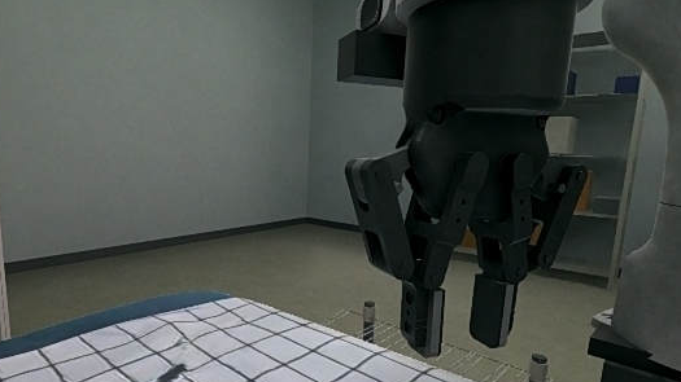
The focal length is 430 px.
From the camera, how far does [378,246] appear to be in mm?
220

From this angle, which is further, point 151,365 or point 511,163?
point 151,365

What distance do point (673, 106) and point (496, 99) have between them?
1.088 feet

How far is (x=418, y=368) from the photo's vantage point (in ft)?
1.239

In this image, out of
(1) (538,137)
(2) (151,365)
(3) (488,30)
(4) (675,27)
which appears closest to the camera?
(3) (488,30)

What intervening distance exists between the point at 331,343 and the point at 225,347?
0.104m

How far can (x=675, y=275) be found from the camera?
15.97 inches

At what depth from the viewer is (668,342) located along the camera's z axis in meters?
0.399

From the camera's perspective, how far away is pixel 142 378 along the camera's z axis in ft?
1.064

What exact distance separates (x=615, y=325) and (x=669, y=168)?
16.2 cm

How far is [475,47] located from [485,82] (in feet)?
0.050

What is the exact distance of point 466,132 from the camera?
8.34 inches

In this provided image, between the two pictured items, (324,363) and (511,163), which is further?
(324,363)

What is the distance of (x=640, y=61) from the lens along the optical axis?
45.5 centimetres

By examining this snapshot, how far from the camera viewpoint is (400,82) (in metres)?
0.276

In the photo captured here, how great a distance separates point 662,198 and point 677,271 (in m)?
0.071

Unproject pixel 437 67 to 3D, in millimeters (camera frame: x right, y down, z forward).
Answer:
(42, -54, 199)

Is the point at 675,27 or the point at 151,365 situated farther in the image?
the point at 675,27

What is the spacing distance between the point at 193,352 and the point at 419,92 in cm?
30.9

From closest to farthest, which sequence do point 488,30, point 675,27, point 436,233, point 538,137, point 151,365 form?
point 488,30, point 436,233, point 538,137, point 151,365, point 675,27

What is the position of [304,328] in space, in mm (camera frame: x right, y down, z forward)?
(-40, 149, 448)

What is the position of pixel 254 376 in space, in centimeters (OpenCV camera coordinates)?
(-7.3, 15.7, 34.4)

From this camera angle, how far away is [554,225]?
0.788 ft
